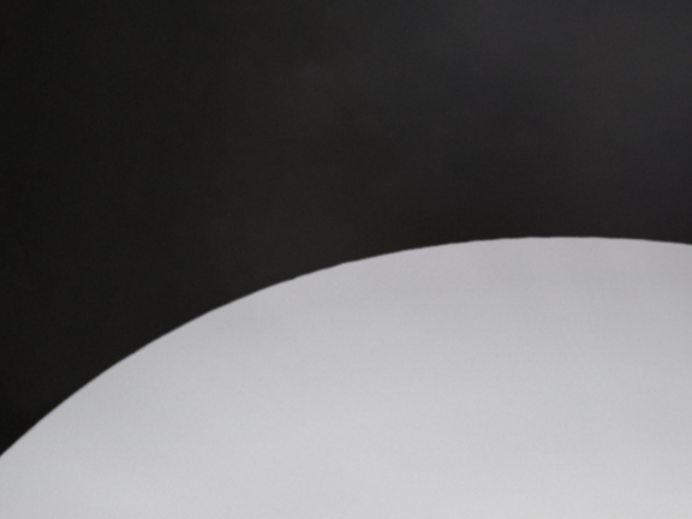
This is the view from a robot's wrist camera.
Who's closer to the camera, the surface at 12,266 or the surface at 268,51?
Closer: the surface at 268,51

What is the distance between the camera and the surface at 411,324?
Approximately 74cm.

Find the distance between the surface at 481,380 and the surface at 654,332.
Somewhere around 16cm.

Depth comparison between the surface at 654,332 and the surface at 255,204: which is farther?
I think the surface at 255,204.

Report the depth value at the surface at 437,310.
76cm from the camera.

